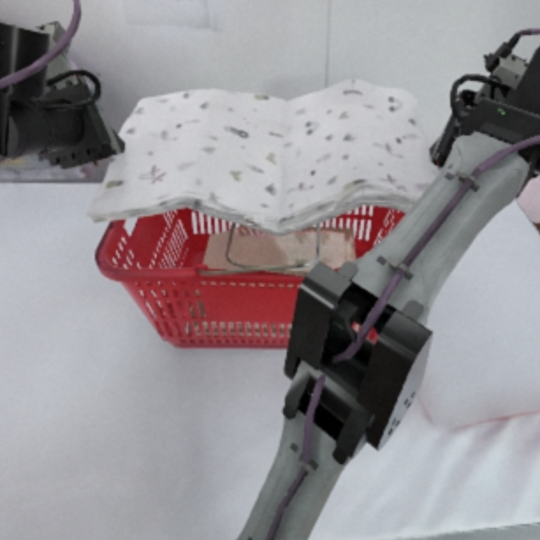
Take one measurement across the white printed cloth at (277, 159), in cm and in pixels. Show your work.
Physical size ≈ 44.1 cm
Opposite edges: (107, 170), (428, 150)
Size in pixels = √((428 - 107)² + (170 - 150)²) = 322 px
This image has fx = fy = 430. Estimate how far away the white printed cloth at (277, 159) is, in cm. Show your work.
Depth = focal length × physical size / size in pixels = 430 × 44.1 / 322 = 58.9 cm
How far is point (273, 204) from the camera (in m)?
0.588
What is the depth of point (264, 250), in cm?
83.8
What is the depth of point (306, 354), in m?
0.313
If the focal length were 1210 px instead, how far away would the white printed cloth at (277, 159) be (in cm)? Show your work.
Depth = focal length × physical size / size in pixels = 1210 × 44.1 / 322 = 165.7 cm
